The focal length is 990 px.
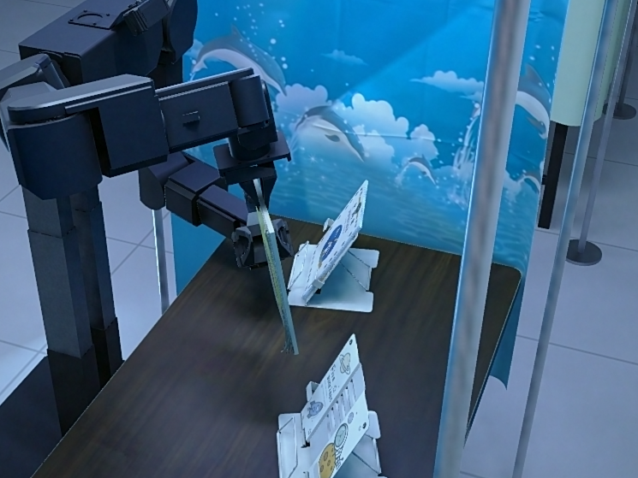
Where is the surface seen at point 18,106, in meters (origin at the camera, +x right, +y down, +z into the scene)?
(-0.337, -0.149, 1.107)

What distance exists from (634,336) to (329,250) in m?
1.47

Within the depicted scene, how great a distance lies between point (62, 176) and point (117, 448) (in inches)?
23.86

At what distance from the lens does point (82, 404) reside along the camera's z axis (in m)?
2.02

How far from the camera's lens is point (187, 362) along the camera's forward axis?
68.42 inches

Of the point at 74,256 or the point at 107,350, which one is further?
the point at 107,350

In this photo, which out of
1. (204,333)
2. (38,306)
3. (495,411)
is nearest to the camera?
(204,333)

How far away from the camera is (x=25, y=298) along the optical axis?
3086 mm

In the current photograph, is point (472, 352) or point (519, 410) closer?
point (472, 352)

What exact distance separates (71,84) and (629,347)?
2017mm

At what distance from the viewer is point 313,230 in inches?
82.62

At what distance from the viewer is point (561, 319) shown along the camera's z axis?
10.045 ft

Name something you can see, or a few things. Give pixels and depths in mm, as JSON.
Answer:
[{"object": "white folding reading stand", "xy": [351, 289], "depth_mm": 1926}, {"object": "white picture book", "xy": [334, 241], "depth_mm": 1892}, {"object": "yellow book", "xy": [286, 321], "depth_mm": 1501}]

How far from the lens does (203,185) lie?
6.333 feet

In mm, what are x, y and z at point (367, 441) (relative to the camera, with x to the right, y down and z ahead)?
(78, 325, 1588)

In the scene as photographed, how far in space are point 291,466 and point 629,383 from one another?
1.58 m

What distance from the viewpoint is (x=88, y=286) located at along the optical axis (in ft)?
6.47

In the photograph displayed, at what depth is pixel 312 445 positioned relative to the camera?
155.0 centimetres
